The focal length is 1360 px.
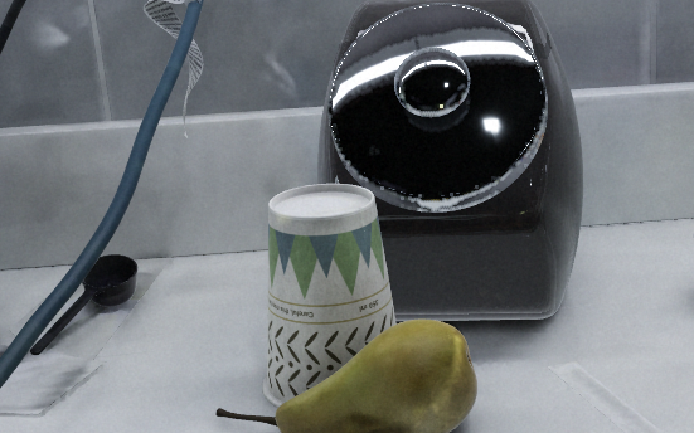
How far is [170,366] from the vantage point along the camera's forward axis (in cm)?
84.0

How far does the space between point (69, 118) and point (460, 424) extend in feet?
1.383

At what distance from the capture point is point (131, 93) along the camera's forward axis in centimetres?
100.5

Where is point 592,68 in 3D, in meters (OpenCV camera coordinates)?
(0.182, -0.109, 1.006)

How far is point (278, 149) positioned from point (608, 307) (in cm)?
27.5

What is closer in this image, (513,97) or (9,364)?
(9,364)

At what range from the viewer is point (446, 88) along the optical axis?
0.766 meters

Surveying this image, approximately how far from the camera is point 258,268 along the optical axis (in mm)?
992

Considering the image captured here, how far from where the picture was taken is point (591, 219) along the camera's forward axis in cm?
102.4

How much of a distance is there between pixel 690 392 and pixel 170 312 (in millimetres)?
358

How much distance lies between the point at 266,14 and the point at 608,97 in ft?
0.839

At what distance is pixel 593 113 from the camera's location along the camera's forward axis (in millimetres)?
998

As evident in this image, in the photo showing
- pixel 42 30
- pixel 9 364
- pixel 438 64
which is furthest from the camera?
pixel 42 30

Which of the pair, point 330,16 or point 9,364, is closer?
point 9,364

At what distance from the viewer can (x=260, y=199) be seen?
3.324 feet

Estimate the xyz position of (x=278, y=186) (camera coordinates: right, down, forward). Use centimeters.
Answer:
(-5.0, -2.1, 101.0)

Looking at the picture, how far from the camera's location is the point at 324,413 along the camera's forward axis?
2.340 feet

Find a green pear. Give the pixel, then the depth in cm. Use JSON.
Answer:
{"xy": [404, 360], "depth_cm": 69.9}
